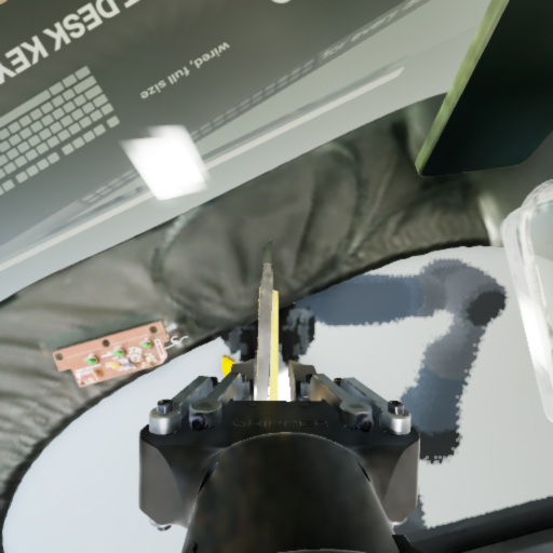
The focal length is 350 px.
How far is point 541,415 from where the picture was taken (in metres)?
0.244

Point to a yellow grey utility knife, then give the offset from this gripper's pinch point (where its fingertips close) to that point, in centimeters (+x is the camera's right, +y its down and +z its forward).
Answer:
(270, 360), offset (0.0, -0.4, -0.8)

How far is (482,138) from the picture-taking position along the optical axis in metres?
0.197

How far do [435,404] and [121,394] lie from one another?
0.211 metres

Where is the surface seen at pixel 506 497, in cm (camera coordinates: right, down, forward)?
(16.0, 15.4, 24.6)

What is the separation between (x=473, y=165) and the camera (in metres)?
0.218

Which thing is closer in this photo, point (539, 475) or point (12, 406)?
point (12, 406)

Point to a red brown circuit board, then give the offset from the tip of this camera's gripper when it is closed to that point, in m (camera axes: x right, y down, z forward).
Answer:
(94,364), offset (-0.110, -0.002, -0.013)

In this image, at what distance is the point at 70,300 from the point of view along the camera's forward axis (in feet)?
0.727

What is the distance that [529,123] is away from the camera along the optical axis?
0.629 feet

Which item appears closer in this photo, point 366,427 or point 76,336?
point 366,427

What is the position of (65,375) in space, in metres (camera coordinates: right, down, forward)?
(-0.134, 0.063, 0.224)

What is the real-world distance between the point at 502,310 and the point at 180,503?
23.1cm

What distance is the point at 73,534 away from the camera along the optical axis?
235mm

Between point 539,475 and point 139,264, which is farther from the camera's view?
point 539,475

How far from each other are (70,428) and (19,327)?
7.3 centimetres

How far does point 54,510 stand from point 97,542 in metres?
0.036

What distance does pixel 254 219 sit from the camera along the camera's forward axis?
0.224 meters

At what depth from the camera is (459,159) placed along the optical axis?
8.28 inches
